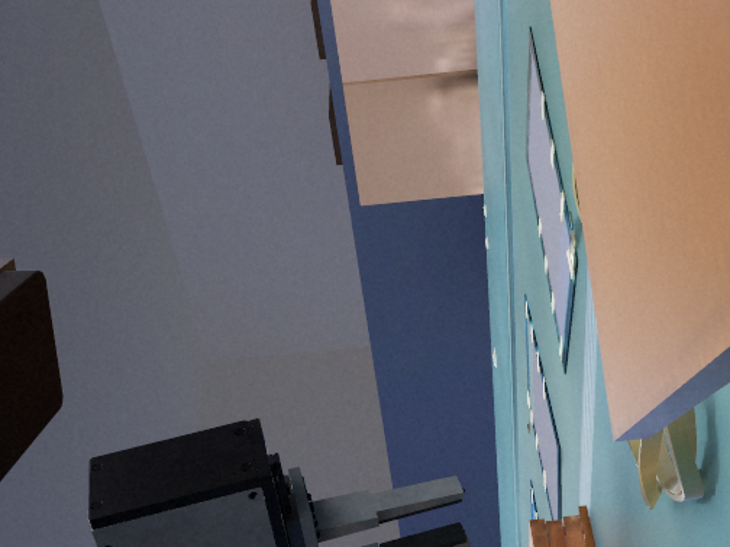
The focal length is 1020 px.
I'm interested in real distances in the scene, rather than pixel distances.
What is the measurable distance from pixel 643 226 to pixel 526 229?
829mm

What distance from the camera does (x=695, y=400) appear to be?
12.5 cm

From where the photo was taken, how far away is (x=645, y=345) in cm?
13.1

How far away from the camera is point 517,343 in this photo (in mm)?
1177

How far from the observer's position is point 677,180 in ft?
0.350

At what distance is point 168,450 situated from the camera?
0.488 meters

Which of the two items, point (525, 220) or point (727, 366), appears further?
point (525, 220)

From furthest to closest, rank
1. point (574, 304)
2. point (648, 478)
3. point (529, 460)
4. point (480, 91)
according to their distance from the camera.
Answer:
point (480, 91)
point (529, 460)
point (574, 304)
point (648, 478)

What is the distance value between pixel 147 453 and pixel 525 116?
49.6 cm

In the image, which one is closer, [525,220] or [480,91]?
[525,220]

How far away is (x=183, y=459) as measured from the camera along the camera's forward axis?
481mm

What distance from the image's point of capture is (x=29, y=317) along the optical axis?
0.265 feet

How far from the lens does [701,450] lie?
0.351m

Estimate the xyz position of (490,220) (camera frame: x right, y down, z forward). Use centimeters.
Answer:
(16.9, -7.1, 137.5)

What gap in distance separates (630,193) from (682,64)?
33mm

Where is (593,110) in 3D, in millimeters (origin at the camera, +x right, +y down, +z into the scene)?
(34, -25, 152)

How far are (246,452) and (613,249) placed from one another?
356mm
